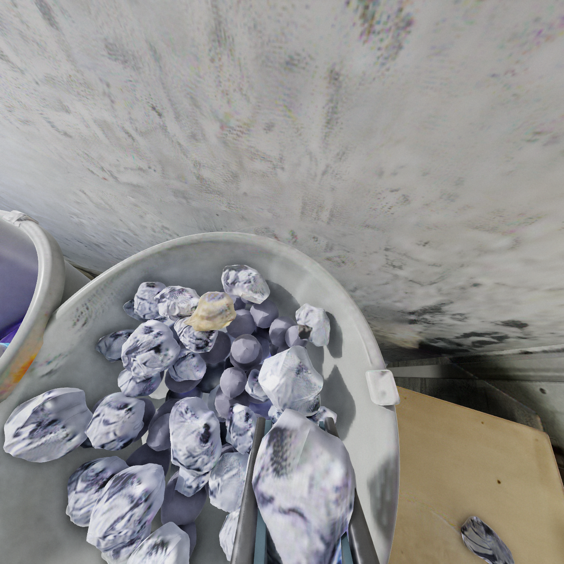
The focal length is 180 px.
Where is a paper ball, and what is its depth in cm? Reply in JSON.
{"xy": [297, 456], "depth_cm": 6.1}
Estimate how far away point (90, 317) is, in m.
0.185
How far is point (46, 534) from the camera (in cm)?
13.0
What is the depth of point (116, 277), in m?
0.189
